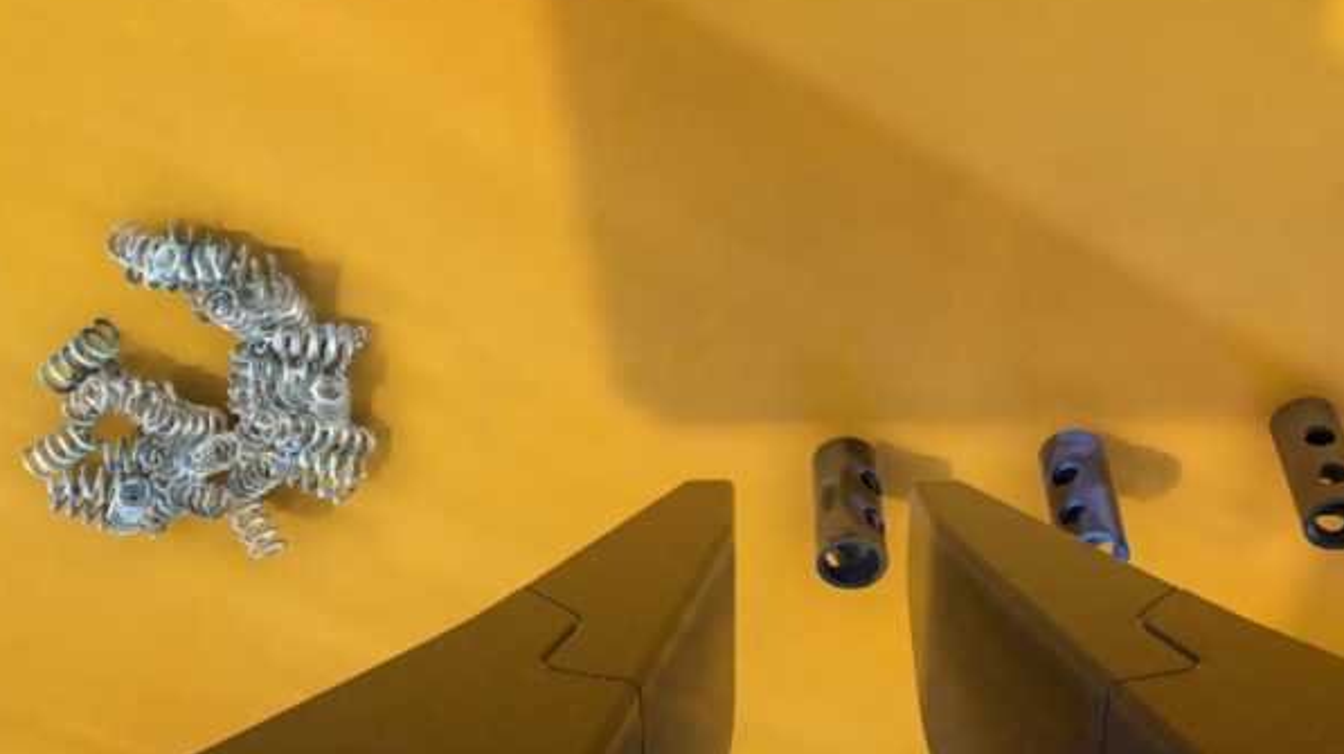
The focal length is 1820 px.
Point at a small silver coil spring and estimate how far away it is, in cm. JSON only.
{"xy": [66, 349], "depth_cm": 21.4}
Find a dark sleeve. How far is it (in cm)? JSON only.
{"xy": [1306, 426], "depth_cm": 21.5}
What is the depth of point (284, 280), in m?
0.202
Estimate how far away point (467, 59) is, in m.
0.193
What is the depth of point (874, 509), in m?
0.214
